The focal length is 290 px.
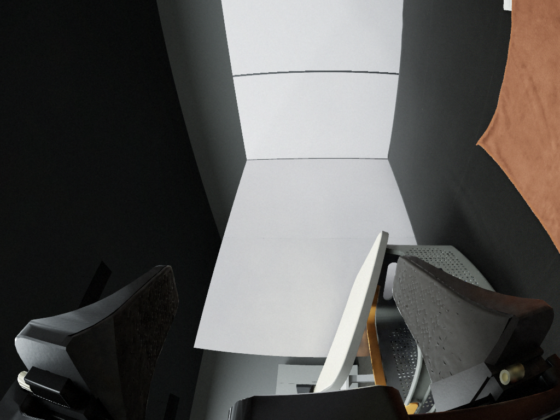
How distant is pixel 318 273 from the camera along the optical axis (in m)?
0.833

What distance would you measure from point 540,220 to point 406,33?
0.815 metres

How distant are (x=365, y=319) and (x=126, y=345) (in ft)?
1.405

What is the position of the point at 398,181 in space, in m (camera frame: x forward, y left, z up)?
(1.070, -0.470, 0.114)

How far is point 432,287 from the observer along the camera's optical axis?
0.303 ft

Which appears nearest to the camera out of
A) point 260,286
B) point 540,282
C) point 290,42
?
point 540,282

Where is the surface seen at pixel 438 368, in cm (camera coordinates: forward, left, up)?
(8.1, -5.7, -5.7)

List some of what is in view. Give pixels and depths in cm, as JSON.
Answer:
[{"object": "box lid", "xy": [359, 298], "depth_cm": 51.2}]

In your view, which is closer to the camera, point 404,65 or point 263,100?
point 404,65

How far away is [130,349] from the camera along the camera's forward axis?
0.253 ft

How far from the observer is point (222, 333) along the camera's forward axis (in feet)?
2.334

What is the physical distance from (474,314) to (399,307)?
52 millimetres

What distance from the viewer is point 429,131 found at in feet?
2.417

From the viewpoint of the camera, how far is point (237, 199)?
3.665ft

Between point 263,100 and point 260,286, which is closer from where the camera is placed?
point 260,286

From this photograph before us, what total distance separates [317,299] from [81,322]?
0.756 meters

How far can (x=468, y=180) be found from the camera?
52.9 cm

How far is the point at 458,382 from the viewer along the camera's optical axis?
0.068m
